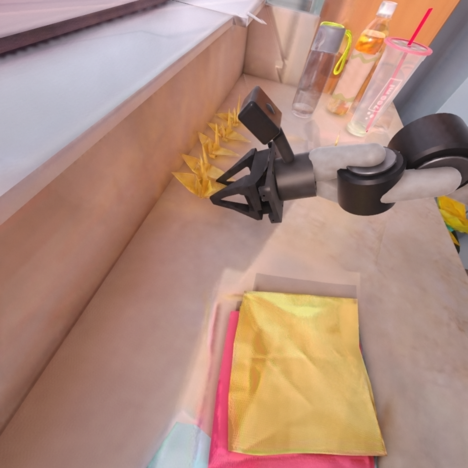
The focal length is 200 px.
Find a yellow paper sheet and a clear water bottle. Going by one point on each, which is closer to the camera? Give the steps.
Yellow paper sheet: pixel (321, 381), depth ≈ 21.8 cm
Clear water bottle: pixel (312, 71), depth ≈ 48.4 cm
Compare the depths: 21.8 < 48.4
Closer: yellow paper sheet
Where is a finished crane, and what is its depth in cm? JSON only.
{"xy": [226, 131], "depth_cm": 45.2}
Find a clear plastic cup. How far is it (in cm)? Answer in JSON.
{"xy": [400, 54], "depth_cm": 40.0}
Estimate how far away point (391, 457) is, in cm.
20.2
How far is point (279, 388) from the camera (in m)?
0.21
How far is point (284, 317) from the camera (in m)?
0.25
